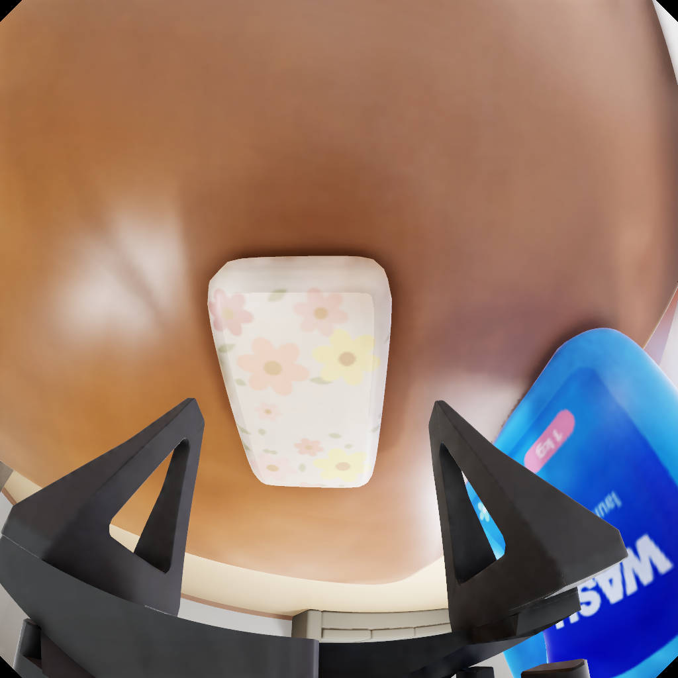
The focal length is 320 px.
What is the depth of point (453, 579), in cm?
7.6
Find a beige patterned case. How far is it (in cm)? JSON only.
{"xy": [309, 418], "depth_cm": 11.4}
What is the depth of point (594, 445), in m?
0.084
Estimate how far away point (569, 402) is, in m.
0.103
